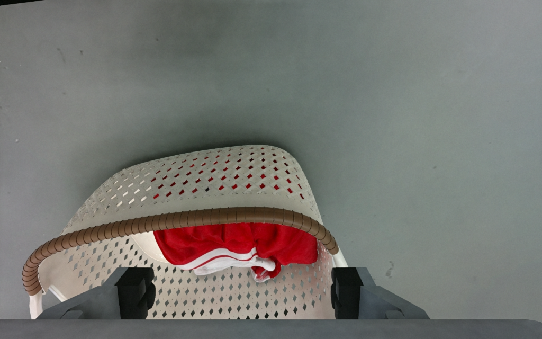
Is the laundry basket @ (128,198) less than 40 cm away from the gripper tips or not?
yep
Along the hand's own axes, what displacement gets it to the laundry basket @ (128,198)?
Shift 12.2 cm to the left, 1.9 cm down and 17.3 cm forward.
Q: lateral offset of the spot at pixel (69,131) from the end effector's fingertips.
21.7 cm to the left, more or less.
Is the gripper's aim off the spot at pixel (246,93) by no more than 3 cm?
nope
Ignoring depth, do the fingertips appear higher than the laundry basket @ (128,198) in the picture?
Nope.
